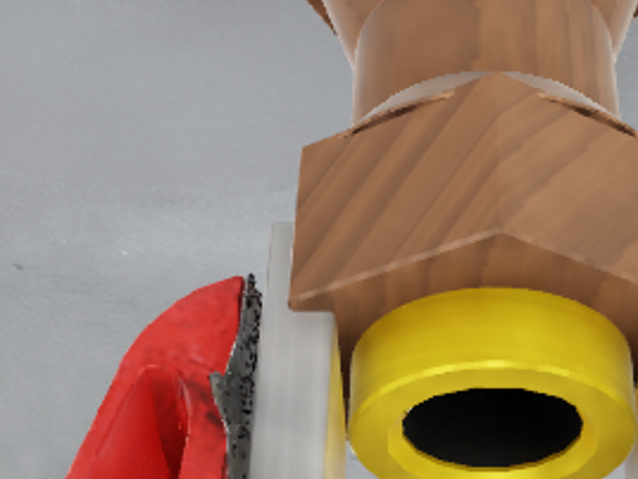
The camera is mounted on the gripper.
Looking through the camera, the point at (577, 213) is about 3.4 in away.
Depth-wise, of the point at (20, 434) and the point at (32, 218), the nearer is the point at (32, 218).
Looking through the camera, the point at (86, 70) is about 9.0 in away.
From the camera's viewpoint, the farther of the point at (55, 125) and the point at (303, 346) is the point at (55, 125).
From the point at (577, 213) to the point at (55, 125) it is 6.6 in.
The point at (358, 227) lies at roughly 3.5 in from the camera.
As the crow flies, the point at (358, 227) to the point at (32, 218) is 7.1 in.
